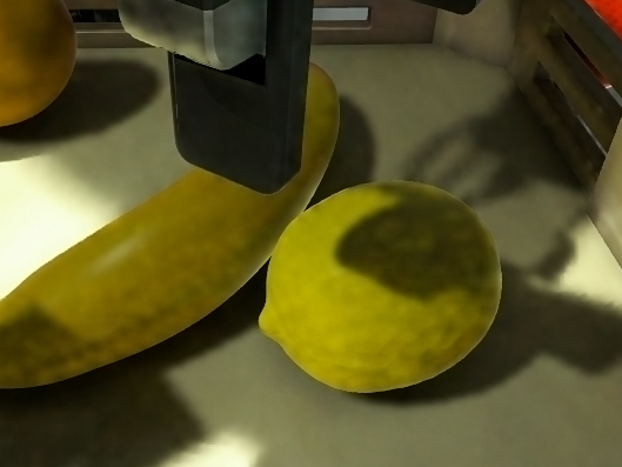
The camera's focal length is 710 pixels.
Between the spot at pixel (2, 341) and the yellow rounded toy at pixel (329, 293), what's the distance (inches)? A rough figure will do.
I'd say 3 inches.

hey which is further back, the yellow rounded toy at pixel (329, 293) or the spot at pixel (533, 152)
The spot at pixel (533, 152).

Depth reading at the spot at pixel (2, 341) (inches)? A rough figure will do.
Approximately 7 inches.

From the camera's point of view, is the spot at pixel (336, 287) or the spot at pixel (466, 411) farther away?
The spot at pixel (466, 411), by depth.

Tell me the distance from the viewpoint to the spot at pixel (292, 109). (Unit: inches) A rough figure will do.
It's about 4 inches away.

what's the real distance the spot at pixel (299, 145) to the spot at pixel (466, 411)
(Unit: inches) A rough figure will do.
That's roughly 4 inches.

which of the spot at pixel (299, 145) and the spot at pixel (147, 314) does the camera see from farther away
That would be the spot at pixel (147, 314).

